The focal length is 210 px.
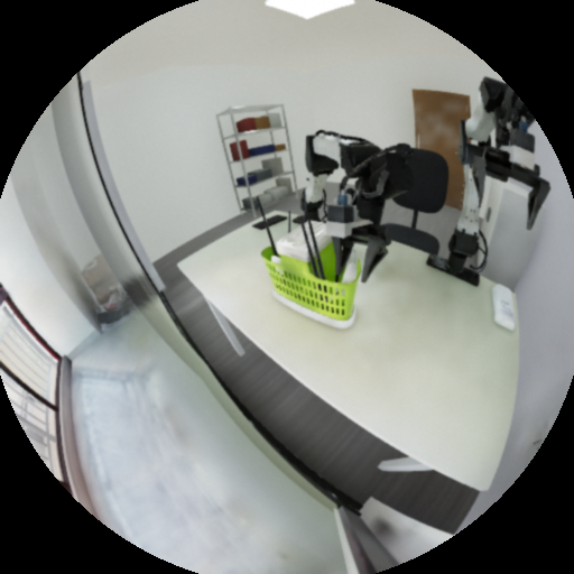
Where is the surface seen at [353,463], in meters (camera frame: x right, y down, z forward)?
(0.312, 0.825, 0.681)

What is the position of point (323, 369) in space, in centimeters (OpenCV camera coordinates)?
(7.2, 16.3, 38.3)

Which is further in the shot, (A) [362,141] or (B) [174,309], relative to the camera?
(B) [174,309]

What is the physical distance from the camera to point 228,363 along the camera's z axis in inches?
48.57

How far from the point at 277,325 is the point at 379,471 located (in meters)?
0.90

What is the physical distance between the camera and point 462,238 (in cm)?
41.7

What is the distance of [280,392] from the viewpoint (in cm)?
104.3

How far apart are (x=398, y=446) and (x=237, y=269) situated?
67.6 centimetres

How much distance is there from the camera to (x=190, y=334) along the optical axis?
1.47m

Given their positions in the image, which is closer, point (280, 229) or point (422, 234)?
point (280, 229)

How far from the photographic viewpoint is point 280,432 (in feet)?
2.85

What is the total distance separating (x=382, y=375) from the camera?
1.138ft

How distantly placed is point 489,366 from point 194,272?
3.147 feet

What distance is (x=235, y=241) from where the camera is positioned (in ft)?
2.90

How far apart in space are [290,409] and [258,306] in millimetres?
729

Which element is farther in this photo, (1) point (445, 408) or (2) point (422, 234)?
(2) point (422, 234)

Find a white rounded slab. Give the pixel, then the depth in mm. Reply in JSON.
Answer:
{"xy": [499, 308], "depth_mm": 345}

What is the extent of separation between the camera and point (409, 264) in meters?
0.58
